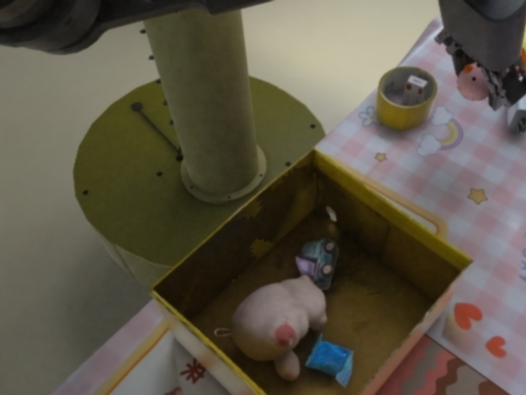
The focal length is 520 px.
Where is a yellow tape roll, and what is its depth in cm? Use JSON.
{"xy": [406, 116], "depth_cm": 72.9}
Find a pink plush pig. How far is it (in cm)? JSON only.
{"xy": [258, 330], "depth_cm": 51.4}
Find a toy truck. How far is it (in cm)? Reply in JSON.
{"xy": [326, 259], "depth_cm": 59.2}
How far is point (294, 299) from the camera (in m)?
0.543
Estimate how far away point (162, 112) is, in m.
1.260
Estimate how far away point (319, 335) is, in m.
0.586
